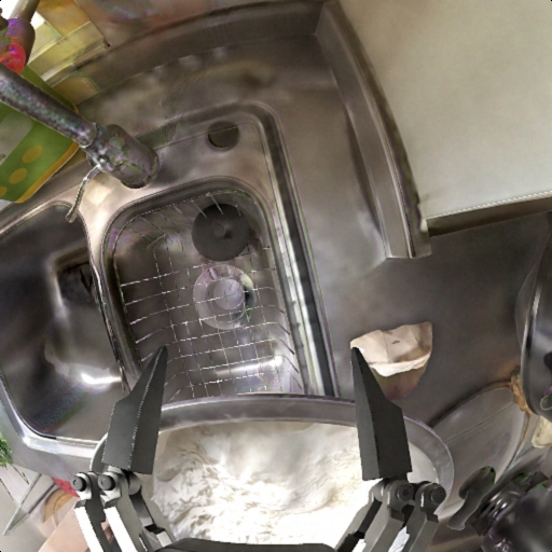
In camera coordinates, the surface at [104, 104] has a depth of 24.4 cm.
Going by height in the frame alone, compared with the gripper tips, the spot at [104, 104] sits higher.
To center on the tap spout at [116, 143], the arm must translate left.
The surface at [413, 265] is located 21.5 cm from the end effector's fingertips.
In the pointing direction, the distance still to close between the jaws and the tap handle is 13.6 cm.
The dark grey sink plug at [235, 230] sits 23.2 cm from the gripper's fingertips.
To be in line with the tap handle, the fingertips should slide 14.8 cm left.
